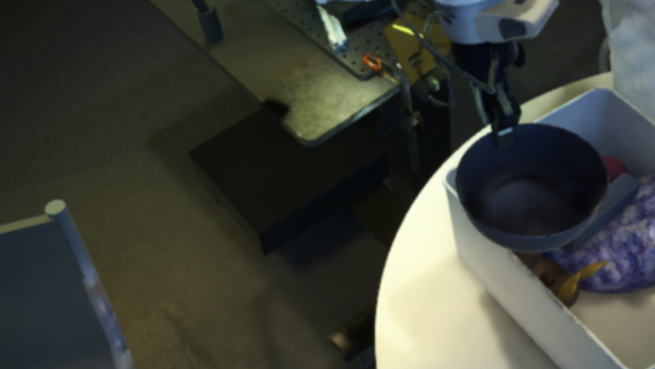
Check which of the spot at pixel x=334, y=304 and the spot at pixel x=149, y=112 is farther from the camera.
spot at pixel x=149, y=112

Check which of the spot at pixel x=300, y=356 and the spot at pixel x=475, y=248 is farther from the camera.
spot at pixel x=300, y=356

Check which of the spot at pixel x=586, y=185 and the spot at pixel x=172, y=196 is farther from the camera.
spot at pixel x=172, y=196

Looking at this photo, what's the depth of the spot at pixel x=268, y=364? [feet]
7.1

